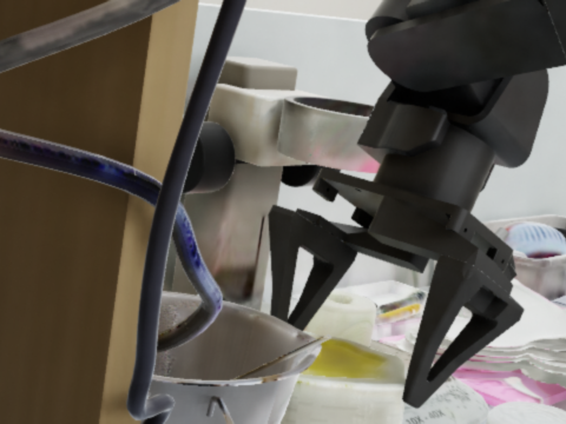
Range to the power cord at (78,28)? Don't use digits. two hundred eighty-six millimetres
Range to pixel (402,352)? Don't use digits. nine hundred forty-one millimetres
Range to pixel (533,349)? Don't use digits. nine hundred seventy-nine millimetres
Range to pixel (229,238)? Don't use digits. nine hundred thirty millimetres
Range to pixel (406,27)? Don't use digits. six hundred forty millimetres
